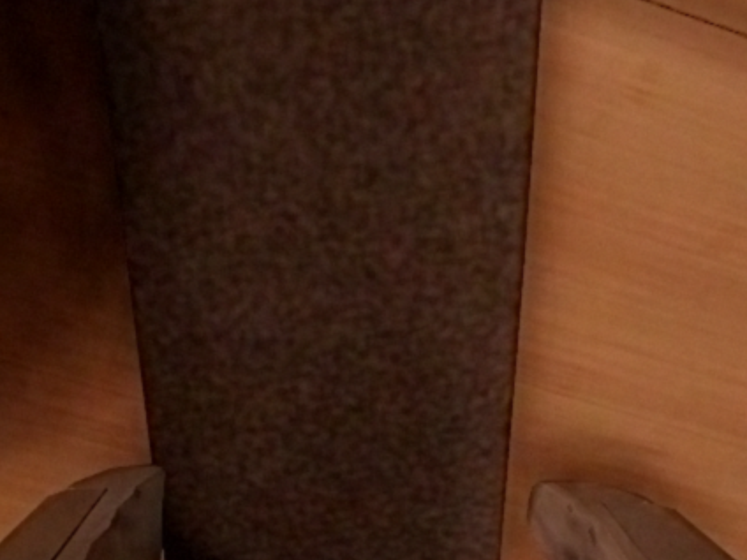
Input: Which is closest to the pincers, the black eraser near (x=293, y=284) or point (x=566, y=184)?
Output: black eraser near (x=293, y=284)
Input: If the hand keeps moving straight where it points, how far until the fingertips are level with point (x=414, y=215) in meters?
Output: 0.012
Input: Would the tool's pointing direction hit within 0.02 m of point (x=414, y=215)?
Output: no
